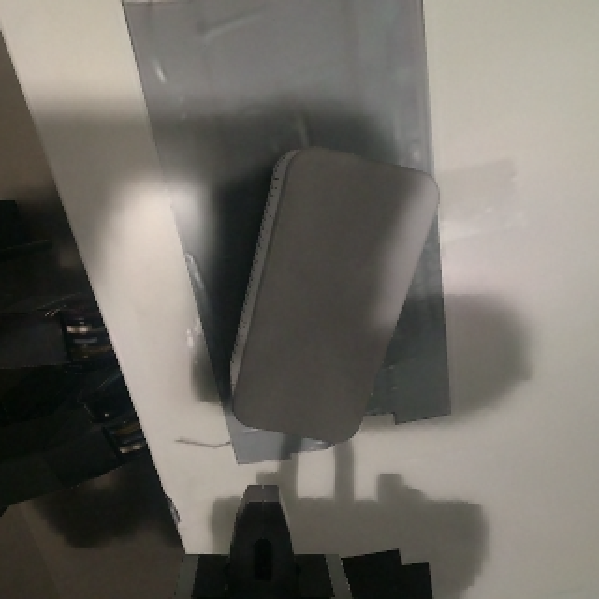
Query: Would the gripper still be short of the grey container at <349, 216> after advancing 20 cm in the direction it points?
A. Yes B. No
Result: B
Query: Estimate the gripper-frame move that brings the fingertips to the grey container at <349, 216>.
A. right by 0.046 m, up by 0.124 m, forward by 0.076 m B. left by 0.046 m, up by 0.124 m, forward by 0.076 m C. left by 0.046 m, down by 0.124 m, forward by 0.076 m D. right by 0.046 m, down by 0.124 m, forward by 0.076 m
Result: A
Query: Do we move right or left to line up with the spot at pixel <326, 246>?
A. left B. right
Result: B
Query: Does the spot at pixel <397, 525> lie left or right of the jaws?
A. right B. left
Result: A
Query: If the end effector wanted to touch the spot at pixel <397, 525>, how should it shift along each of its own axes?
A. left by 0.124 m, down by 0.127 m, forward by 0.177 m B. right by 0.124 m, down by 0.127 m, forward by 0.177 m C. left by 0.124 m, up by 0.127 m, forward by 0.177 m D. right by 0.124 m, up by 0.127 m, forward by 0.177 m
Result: B
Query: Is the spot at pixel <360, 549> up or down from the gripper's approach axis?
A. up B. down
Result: B
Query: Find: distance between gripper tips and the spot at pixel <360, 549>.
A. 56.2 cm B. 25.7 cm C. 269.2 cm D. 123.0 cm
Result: B
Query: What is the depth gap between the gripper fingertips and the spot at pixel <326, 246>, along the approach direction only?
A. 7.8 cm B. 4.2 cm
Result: A
